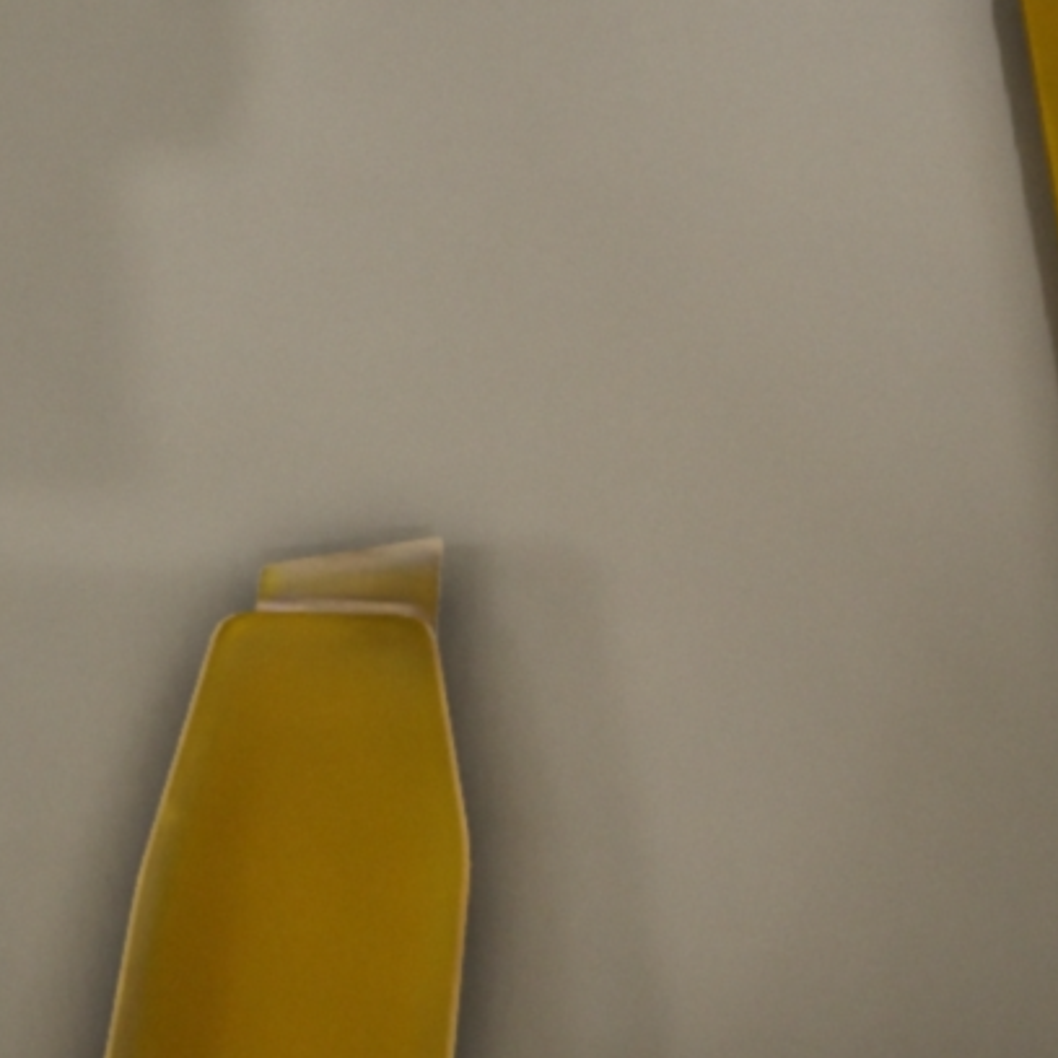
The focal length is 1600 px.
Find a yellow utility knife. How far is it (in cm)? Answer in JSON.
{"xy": [353, 945], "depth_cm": 15.3}
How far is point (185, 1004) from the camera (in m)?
0.15
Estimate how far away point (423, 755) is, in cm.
16.1
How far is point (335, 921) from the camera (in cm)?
15.3
